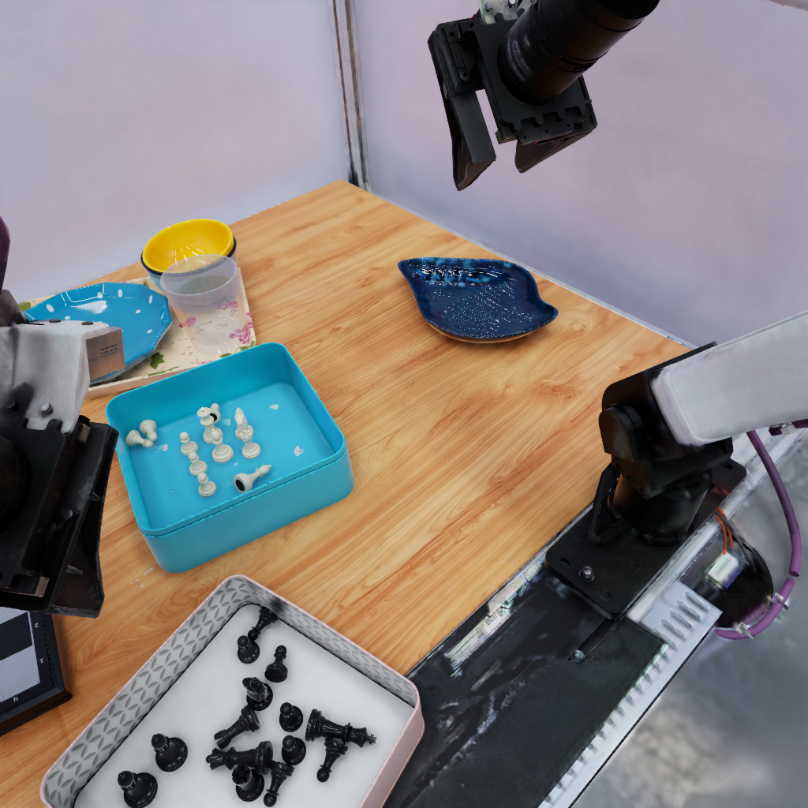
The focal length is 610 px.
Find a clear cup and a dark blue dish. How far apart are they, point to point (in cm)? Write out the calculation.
Clear cup: pixel (203, 289), depth: about 72.1 cm
Dark blue dish: pixel (491, 311), depth: about 74.5 cm
Difference in the image plane: about 34.7 cm
Depth difference = 74.5 - 72.1 = 2.4 cm
Straight-line distance = sqrt(difference in the image plane^2 + depth difference^2) = sqrt(34.7^2 + 2.4^2) = 34.8 cm
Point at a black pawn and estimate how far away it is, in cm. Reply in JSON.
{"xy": [283, 769], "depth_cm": 38.3}
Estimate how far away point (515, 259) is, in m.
0.923
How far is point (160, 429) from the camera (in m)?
0.630
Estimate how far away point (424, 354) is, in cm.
70.2
